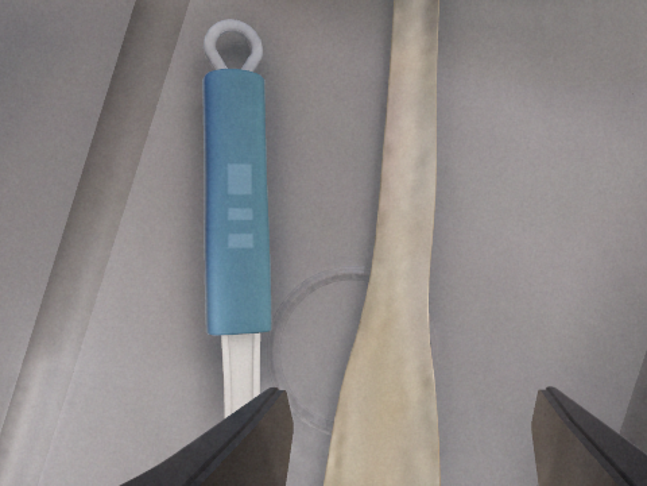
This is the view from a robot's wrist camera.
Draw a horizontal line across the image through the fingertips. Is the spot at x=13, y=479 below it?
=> Yep
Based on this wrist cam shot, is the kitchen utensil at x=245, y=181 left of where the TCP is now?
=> Yep
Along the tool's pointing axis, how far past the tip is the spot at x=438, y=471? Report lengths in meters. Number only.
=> 0.016
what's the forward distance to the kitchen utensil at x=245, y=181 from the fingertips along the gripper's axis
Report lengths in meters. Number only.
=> 0.056
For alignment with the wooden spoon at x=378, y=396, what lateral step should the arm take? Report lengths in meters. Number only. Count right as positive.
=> -0.008
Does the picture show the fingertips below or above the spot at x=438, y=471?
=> Above
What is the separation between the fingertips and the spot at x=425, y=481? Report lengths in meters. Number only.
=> 0.056
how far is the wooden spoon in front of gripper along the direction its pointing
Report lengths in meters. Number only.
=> 0.028
